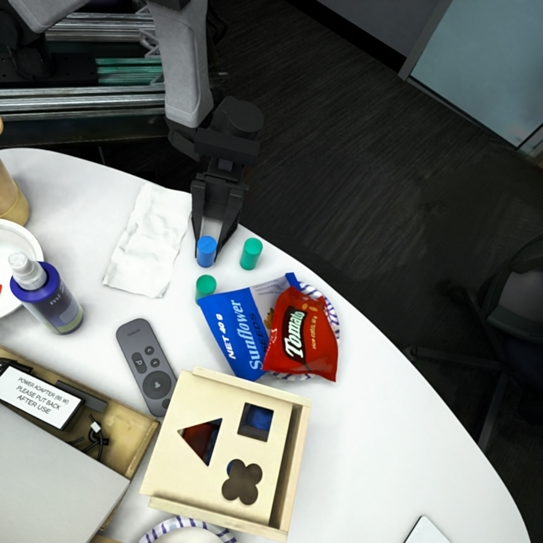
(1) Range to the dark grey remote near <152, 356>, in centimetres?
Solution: 56.8 cm.
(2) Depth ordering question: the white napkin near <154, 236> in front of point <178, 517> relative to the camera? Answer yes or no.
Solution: No.
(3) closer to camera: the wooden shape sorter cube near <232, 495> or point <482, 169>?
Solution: The wooden shape sorter cube near <232, 495>.
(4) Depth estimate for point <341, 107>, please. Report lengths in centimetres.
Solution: 203.9 cm.
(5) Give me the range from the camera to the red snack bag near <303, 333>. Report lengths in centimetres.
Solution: 53.5 cm.
